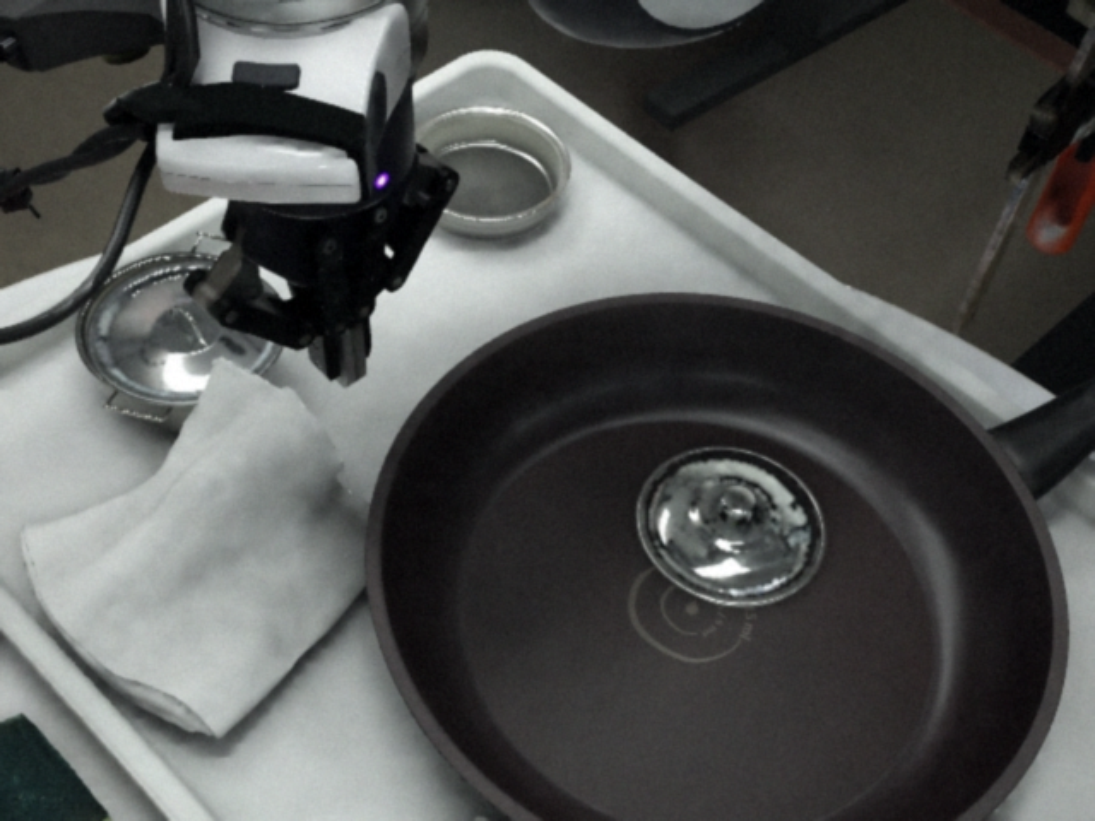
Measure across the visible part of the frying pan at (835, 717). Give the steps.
Real size ≈ 31.4 cm
Edges: (364, 556), (1056, 556)
Apparent size = 1056 − 364 = 692 px
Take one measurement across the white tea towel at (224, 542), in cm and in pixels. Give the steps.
Real size ≈ 14.2 cm
Edges: (85, 663), (335, 447)
Apparent size = √((335 − 85)² + (663 − 447)²) = 330 px
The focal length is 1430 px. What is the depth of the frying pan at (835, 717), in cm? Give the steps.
Depth = focal length × real size ÷ apparent size = 1430 × 31.4 ÷ 692 = 64.9 cm
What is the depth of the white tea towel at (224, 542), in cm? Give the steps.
Depth = focal length × real size ÷ apparent size = 1430 × 14.2 ÷ 330 = 61.5 cm
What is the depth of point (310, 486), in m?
0.660
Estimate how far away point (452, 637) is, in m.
0.659
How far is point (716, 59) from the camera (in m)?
2.076
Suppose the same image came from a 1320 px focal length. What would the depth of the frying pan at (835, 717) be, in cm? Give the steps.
Depth = focal length × real size ÷ apparent size = 1320 × 31.4 ÷ 692 = 59.9 cm
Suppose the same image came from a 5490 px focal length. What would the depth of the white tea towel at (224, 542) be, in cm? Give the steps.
Depth = focal length × real size ÷ apparent size = 5490 × 14.2 ÷ 330 = 236.2 cm
